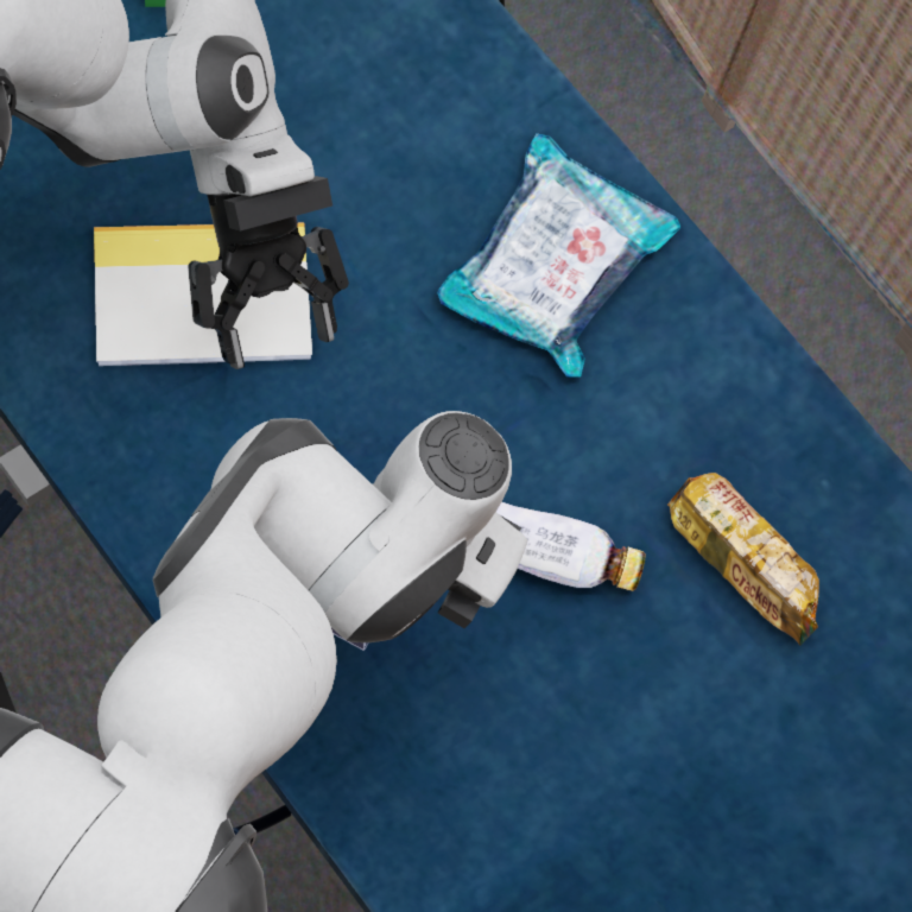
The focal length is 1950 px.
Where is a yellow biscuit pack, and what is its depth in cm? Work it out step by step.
Location: (713, 537)
Endpoints: (682, 485), (816, 623)
Size in pixels = √((816 − 682)² + (623 − 485)²) = 192 px
Physical size ≈ 18.2 cm
Distance = focal length × physical size / size in pixels = 1950 × 18.2 / 192 = 184.8 cm
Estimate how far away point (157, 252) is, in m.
1.958
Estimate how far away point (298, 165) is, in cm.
168.4
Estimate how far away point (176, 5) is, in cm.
167.1
